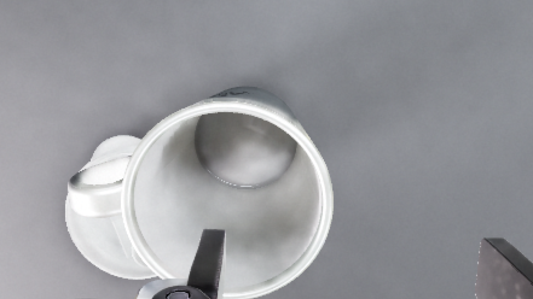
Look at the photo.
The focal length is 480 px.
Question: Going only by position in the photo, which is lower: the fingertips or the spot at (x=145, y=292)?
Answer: the spot at (x=145, y=292)

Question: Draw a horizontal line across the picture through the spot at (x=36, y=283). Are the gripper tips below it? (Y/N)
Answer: N

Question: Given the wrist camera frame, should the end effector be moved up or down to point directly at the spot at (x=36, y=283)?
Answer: down

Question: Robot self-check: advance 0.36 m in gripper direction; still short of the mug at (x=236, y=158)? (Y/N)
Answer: N

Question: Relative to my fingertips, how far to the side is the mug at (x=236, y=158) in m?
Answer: 0.046 left

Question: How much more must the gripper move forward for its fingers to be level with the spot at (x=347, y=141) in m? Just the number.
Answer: 0.154

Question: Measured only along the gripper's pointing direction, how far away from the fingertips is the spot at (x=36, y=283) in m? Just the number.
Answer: 0.160

